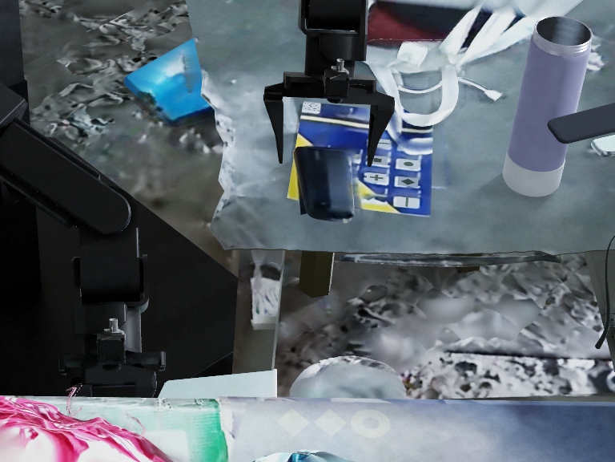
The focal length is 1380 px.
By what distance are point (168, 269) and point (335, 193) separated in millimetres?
473

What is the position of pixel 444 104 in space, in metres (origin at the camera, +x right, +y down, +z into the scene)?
(0.173, -0.160, 1.746)

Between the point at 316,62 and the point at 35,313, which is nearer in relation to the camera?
the point at 316,62

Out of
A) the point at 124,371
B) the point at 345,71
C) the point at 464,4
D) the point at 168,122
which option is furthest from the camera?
the point at 168,122

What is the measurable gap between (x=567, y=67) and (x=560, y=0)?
481 mm

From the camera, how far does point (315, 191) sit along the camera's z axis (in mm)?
1573

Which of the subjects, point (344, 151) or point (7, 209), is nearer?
point (344, 151)

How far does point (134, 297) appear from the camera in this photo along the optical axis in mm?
1350

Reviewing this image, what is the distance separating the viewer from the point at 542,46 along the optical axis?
4.935 feet

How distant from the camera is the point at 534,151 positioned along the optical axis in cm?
158.1

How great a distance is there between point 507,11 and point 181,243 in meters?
0.57

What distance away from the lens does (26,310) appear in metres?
1.89

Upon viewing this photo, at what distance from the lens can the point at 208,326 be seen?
6.207 ft

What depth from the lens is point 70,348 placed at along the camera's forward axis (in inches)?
72.48

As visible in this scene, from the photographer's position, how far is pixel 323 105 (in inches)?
68.39

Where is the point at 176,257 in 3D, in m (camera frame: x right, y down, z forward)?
(-0.190, 0.038, 1.998)

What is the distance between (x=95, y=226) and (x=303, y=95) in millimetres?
350
